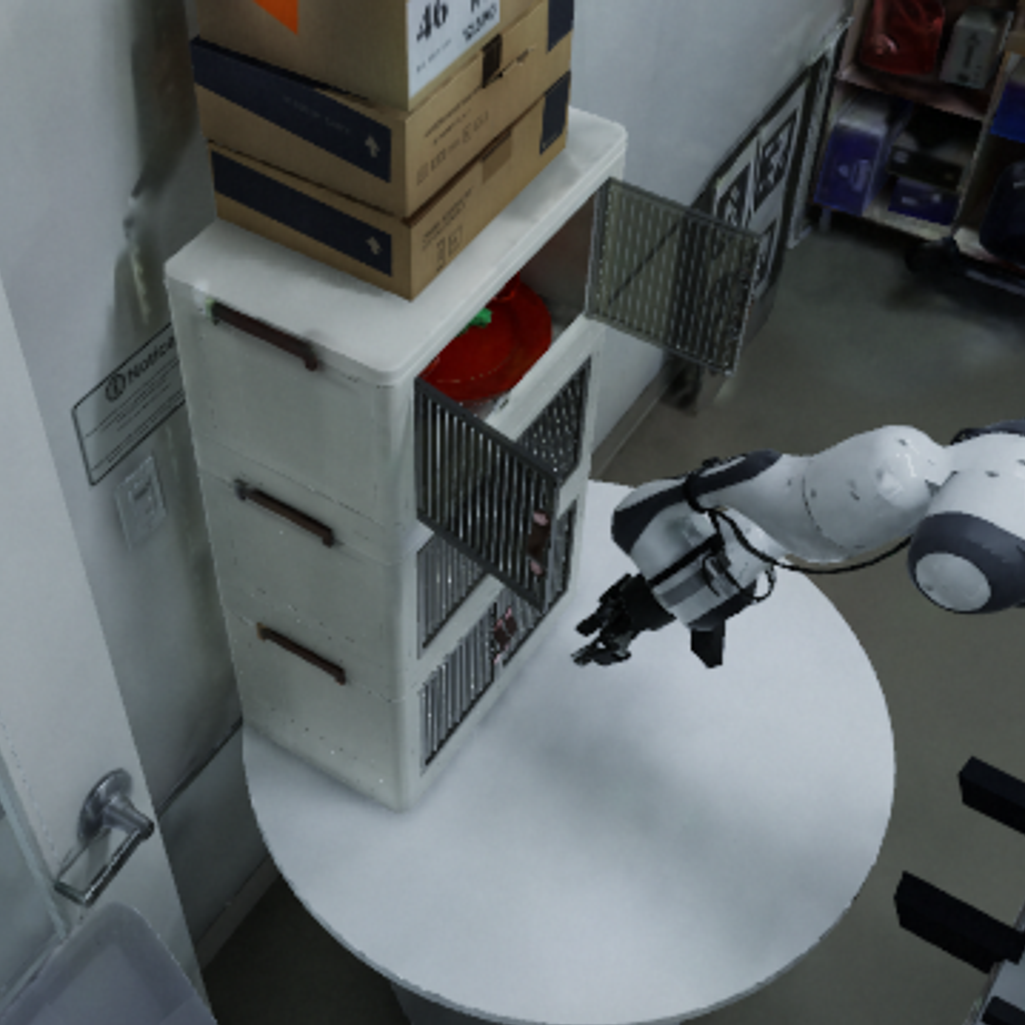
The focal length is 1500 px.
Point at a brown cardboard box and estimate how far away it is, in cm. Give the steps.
Pixel: (518, 72)
Opposite edges: (202, 135), (533, 102)
Apparent size = sqrt((533 - 202)^2 + (135 - 102)^2) = 333 px
True size ≈ 33.5 cm
Depth = focal length * true size / apparent size = 1500 * 33.5 / 333 = 150.9 cm
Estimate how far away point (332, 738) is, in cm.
201.2
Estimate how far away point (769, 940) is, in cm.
190.7
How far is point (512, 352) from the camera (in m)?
1.82
